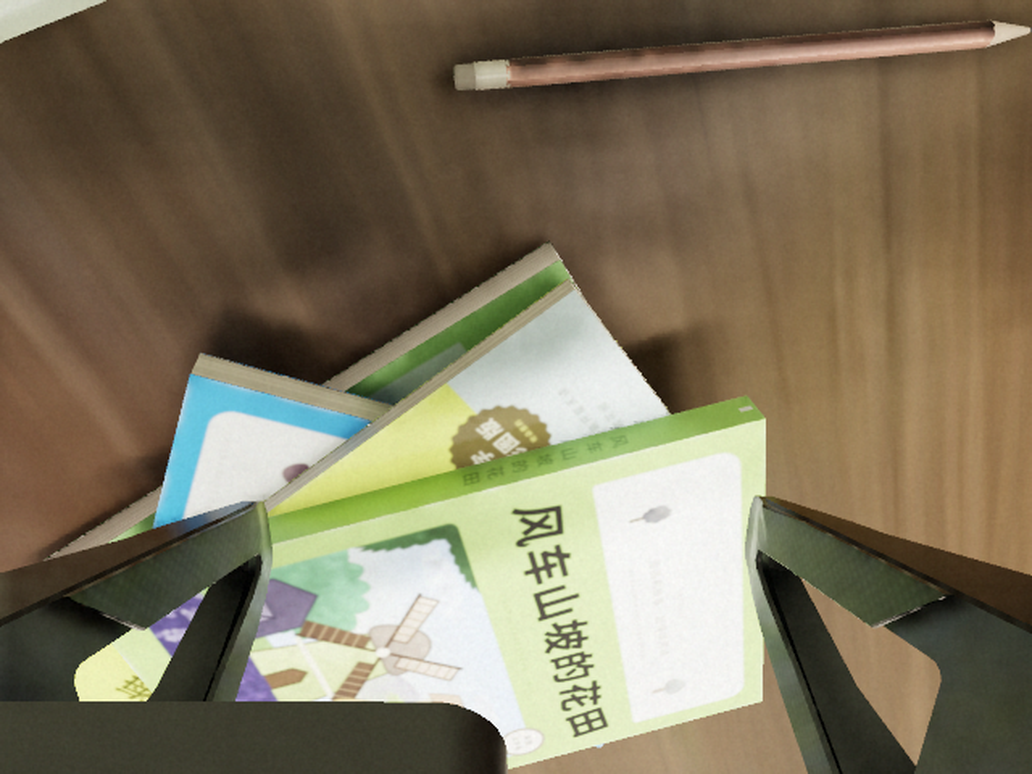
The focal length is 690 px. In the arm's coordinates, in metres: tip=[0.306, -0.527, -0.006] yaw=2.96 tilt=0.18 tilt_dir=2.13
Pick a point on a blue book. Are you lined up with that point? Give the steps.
Blue book: at (224, 432)
Going straight down, the gripper lands at: (482, 365)
Error right in the image: about -0.078 m
Error up in the image: about -0.022 m
Image right, in the arm's axes = (cos(yaw), sin(yaw)) = (cos(2.96), sin(2.96)) = (-0.984, 0.181)
Image up, in the arm's axes = (-sin(yaw), cos(yaw)) = (-0.181, -0.984)
Move = error right * image right + error up * image up = -0.078 * (-0.984, 0.181) + (-0.022) * (-0.181, -0.984) = (0.081, 0.008) m
New position = tip + move = (0.306, -0.527) + (0.081, 0.008) = (0.387, -0.519) m
Distance to move = sqrt(0.081^2 + 0.008^2) = 0.081 m
Lined up (within 0.02 m)? 0.081 >= 0.02, so no
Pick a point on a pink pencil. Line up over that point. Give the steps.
Pink pencil: at (811, 44)
Going straight down, the gripper lands at: (482, 365)
Error right in the image: about 0.104 m
Error up in the image: about 0.081 m
Image right, in the arm's axes = (cos(yaw), sin(yaw)) = (cos(2.96), sin(2.96)) = (-0.984, 0.181)
Image up, in the arm's axes = (-sin(yaw), cos(yaw)) = (-0.181, -0.984)
Move = error right * image right + error up * image up = 0.104 * (-0.984, 0.181) + 0.081 * (-0.181, -0.984) = (-0.117, -0.061) m
New position = tip + move = (0.306, -0.527) + (-0.117, -0.061) = (0.189, -0.588) m
Distance to move = sqrt((-0.117)^2 + (-0.061)^2) = 0.132 m
Already lined up (within 0.02 m)? 0.132 >= 0.02, so no
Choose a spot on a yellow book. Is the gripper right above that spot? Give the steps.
Yellow book: at (555, 386)
Going straight down, the gripper lands at: (482, 365)
Error right in the image: about 0.022 m
Error up in the image: about -0.009 m
Image right, in the arm's axes = (cos(yaw), sin(yaw)) = (cos(2.96), sin(2.96)) = (-0.984, 0.181)
Image up, in the arm's axes = (-sin(yaw), cos(yaw)) = (-0.181, -0.984)
Move = error right * image right + error up * image up = 0.022 * (-0.984, 0.181) + (-0.009) * (-0.181, -0.984) = (-0.020, 0.013) m
New position = tip + move = (0.306, -0.527) + (-0.020, 0.013) = (0.286, -0.514) m
Distance to move = sqrt((-0.020)^2 + 0.013^2) = 0.024 m
Lined up (within 0.02 m)? 0.024 >= 0.02, so no
